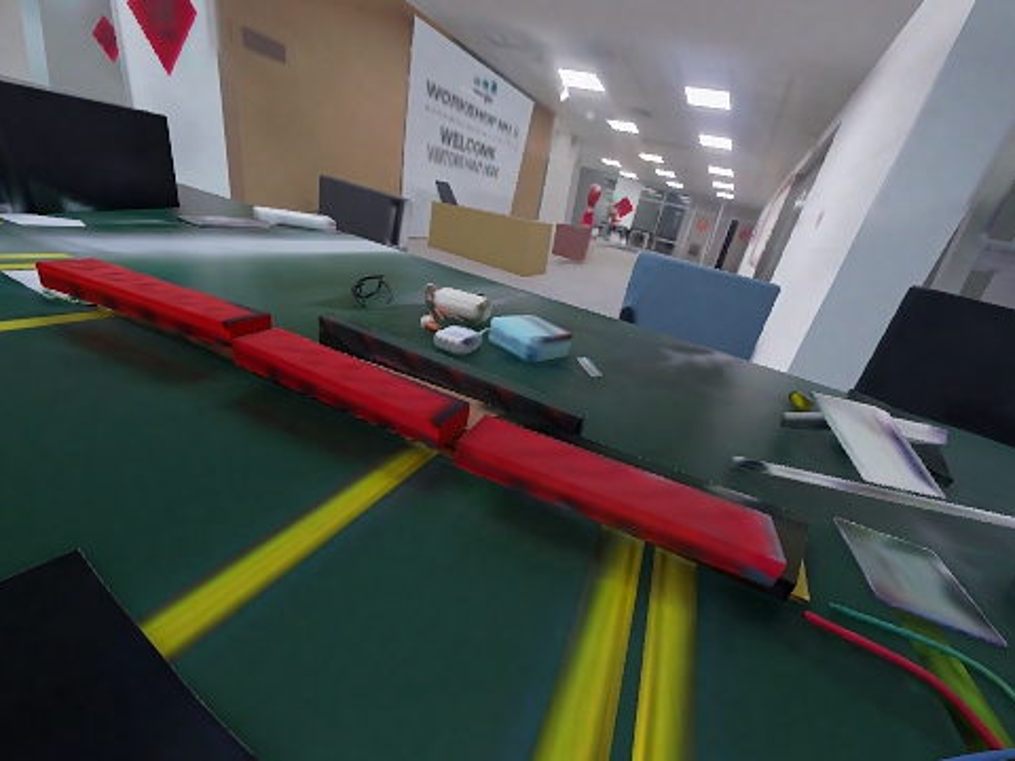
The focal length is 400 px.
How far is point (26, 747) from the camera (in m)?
0.133
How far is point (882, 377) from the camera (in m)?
1.163
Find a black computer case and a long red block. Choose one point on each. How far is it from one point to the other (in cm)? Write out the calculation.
Black computer case: at (37, 165), depth ≈ 62.1 cm
Long red block: at (726, 546), depth ≈ 24.0 cm
Difference in the image plane ≈ 100.2 cm
Depth difference = 62.1 - 24.0 = 38.1 cm
Total distance = √(difference in the image plane² + depth difference²) = √(100.2² + 38.1²) = 107.2 cm
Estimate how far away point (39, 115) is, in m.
0.612
